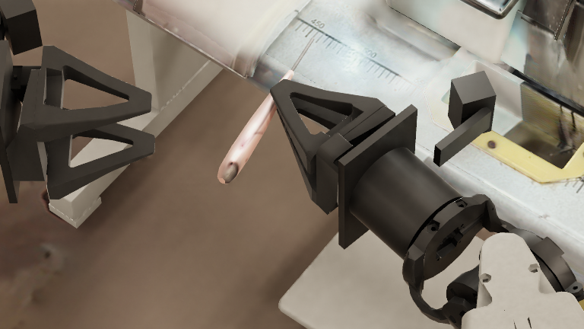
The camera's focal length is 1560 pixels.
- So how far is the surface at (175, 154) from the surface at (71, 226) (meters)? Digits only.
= 0.17
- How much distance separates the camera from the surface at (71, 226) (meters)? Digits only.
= 2.04
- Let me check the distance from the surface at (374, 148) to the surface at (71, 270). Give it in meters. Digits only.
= 1.07
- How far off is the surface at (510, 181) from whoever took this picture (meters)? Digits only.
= 1.17
